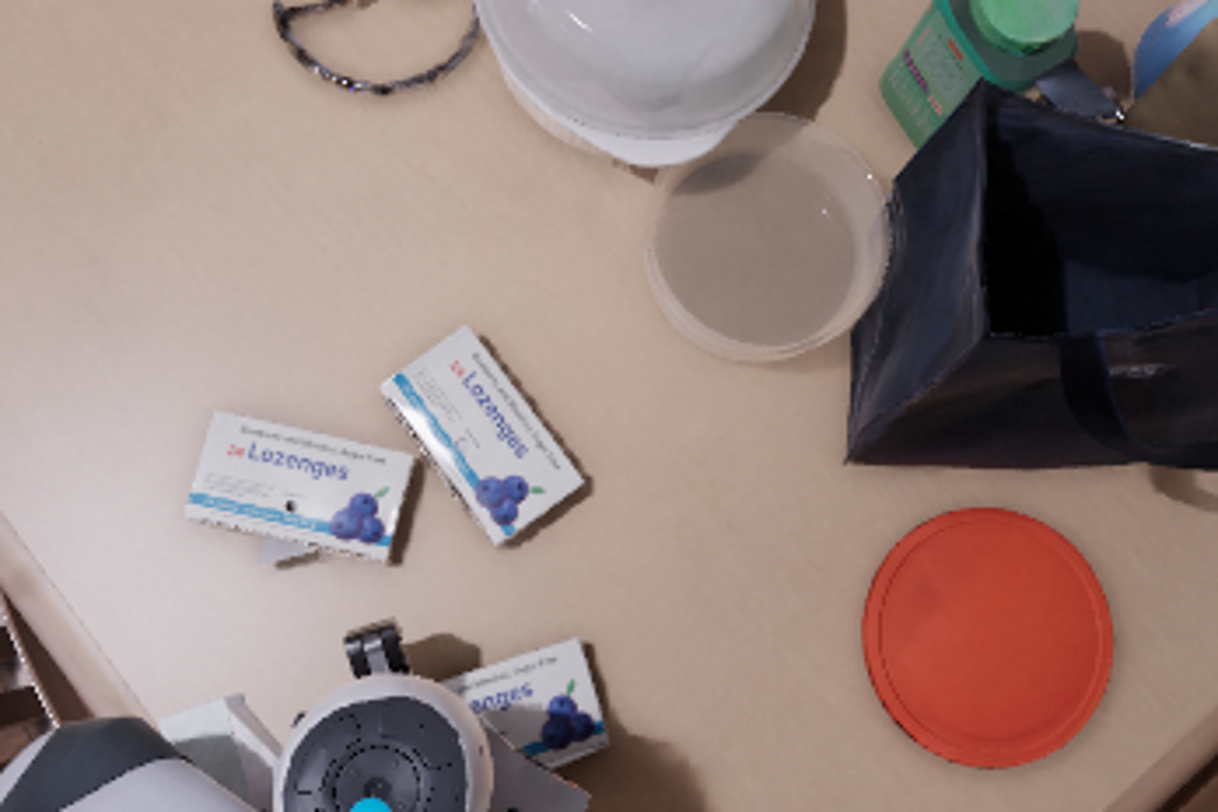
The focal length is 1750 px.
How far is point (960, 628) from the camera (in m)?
1.081
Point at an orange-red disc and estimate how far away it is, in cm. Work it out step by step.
Location: (939, 635)
Opposite edges: (896, 546), (1080, 730)
Size in pixels = √((1080 - 896)² + (730 - 546)²) = 260 px
Actual size ≈ 15.9 cm
Depth = focal length × actual size / size in pixels = 1750 × 15.9 / 260 = 107.0 cm
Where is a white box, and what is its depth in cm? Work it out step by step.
Location: (365, 488)
Opposite edges: (196, 478), (398, 524)
Size in pixels = √((398 - 196)² + (524 - 478)²) = 207 px
Actual size ≈ 11.9 cm
Depth = focal length × actual size / size in pixels = 1750 × 11.9 / 207 = 100.6 cm
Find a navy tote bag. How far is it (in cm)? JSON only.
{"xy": [1016, 232], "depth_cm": 111.3}
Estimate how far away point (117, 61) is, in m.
1.099
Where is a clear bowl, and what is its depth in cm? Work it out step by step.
Location: (761, 250)
Opposite edges: (658, 307), (874, 175)
Size in pixels = √((874 - 658)² + (307 - 175)²) = 253 px
Actual size ≈ 15.7 cm
Depth = focal length × actual size / size in pixels = 1750 × 15.7 / 253 = 108.6 cm
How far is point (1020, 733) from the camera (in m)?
1.071
